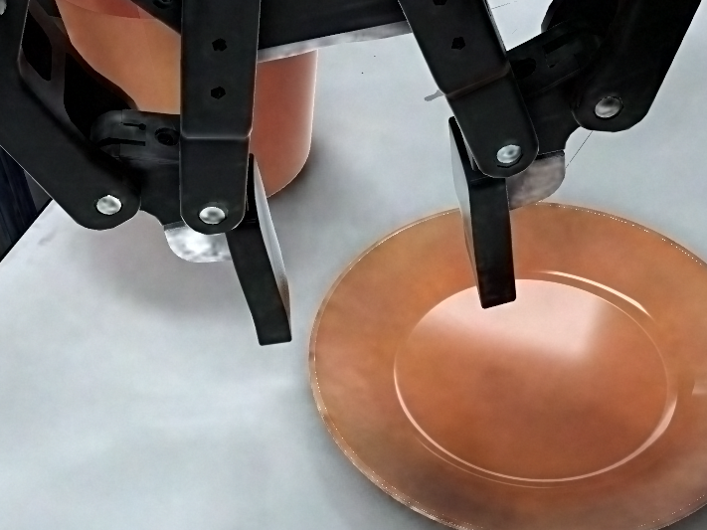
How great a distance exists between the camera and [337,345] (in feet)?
0.868

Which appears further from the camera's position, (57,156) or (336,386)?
(336,386)

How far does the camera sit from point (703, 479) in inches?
9.24

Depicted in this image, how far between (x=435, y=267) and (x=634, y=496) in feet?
0.260

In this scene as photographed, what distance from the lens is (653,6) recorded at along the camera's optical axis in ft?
0.608

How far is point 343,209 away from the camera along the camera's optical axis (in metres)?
0.310

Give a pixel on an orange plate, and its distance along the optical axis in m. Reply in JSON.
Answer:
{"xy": [664, 343], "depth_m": 0.269}

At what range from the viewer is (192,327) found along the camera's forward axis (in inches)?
11.06

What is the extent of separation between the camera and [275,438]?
0.256 meters

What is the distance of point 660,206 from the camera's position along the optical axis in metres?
0.307

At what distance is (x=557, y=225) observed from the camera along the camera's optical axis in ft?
0.954

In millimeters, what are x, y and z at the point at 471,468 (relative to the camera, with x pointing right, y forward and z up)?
(26, 246, -45)

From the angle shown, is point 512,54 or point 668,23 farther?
point 512,54

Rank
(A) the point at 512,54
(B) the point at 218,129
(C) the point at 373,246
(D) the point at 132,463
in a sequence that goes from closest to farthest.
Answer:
(B) the point at 218,129
(A) the point at 512,54
(D) the point at 132,463
(C) the point at 373,246

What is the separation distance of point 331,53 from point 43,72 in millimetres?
178

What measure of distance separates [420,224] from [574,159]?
0.194ft

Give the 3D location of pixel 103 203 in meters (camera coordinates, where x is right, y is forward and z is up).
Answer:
(-0.045, 0.201, 0.011)

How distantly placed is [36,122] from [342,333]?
10.3 centimetres
